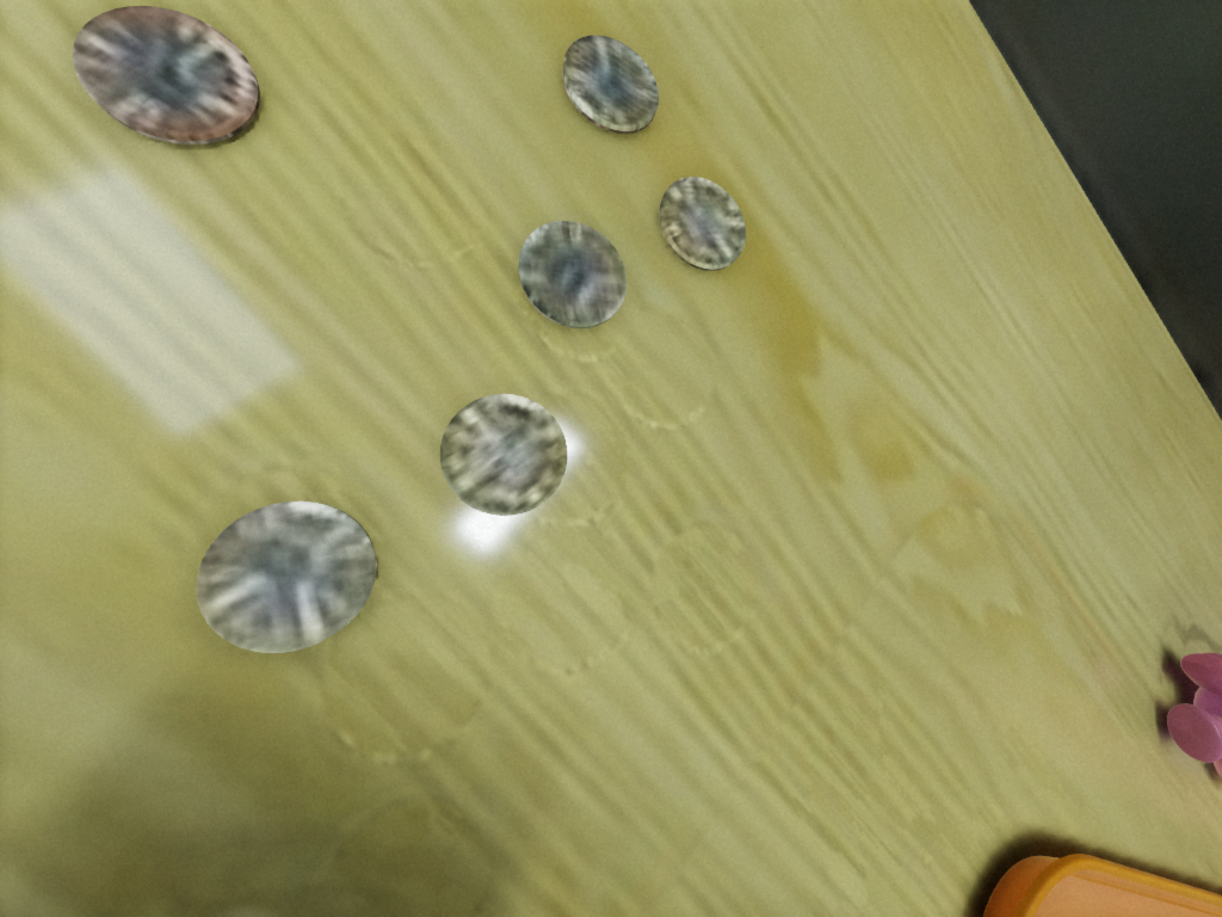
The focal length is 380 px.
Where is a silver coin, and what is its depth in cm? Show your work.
Position in the image: (247, 584)
Endpoints: (253, 511), (319, 642)
Size in pixels = sqrt((319 - 253)**2 + (642 - 511)**2) = 147 px
Real size ~ 2.5 cm
Distance from the camera = focal length * real size / size in pixels = 380 * 2.5 / 147 = 6.5 cm
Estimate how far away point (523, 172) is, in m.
0.09
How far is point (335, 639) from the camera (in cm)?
6.7
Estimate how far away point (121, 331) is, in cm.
6.3
